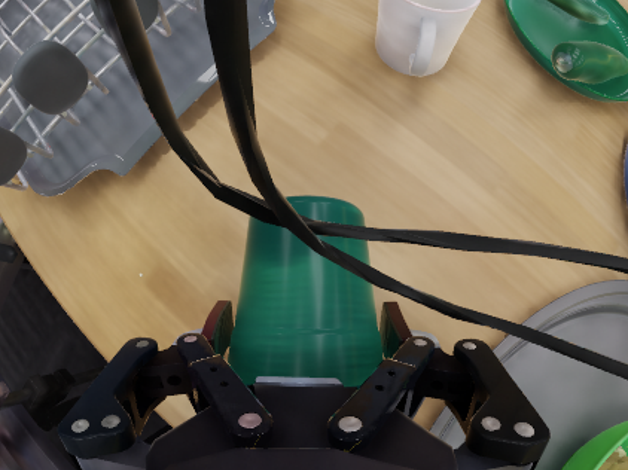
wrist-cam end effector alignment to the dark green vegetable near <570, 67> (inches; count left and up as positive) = -7.8, +6.1
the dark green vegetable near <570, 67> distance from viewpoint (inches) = 8.9
